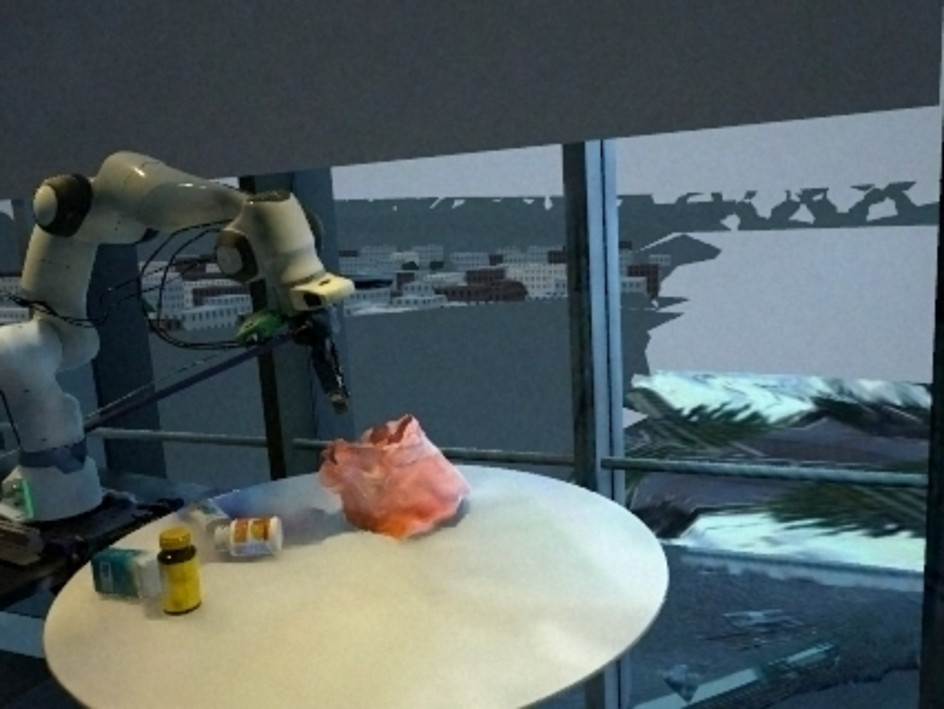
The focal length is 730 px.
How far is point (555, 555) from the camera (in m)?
1.128
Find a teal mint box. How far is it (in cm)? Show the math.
Position in the image: (122, 579)
Opposite edges: (124, 595), (128, 549)
Span in pixels = sqrt((128 - 124)**2 + (595 - 549)**2) = 46 px
Real span ~ 6.3 cm
Distance from the camera = focal length * real span / span in pixels = 730 * 6.3 / 46 = 100.0 cm
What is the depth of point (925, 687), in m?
1.749
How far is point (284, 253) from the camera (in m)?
1.063
